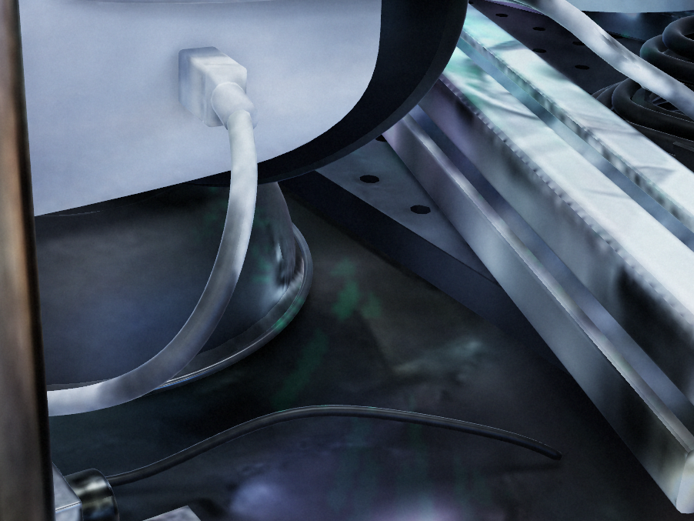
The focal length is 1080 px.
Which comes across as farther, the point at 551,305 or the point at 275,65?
the point at 551,305

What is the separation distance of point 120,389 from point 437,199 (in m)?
0.158

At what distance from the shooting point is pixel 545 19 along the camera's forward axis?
0.523 meters

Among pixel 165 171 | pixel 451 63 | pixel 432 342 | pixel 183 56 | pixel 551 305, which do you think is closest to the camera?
pixel 183 56

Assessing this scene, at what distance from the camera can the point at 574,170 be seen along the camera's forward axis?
0.254 meters

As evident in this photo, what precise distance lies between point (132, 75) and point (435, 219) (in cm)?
13.2

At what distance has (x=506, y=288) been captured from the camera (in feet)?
0.908

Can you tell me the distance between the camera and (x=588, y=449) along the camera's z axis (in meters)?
0.245

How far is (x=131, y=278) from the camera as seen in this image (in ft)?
0.818

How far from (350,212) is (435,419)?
11.7 cm

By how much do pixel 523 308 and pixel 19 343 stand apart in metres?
0.153

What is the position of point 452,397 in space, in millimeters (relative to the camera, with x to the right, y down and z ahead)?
(25, 33, 260)

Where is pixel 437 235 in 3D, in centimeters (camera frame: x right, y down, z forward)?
(2.6, -0.7, 30.9)

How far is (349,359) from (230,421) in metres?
0.039

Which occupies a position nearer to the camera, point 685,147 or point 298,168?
point 298,168

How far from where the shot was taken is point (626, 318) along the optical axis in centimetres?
21.9

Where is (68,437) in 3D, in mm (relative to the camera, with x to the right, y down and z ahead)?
(-62, 39, 239)

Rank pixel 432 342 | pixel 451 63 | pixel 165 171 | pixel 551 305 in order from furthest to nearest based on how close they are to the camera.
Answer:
pixel 451 63, pixel 432 342, pixel 551 305, pixel 165 171

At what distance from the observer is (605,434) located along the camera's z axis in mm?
251

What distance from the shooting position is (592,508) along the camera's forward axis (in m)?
0.228

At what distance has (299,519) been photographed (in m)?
0.220

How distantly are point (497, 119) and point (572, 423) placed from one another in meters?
0.081
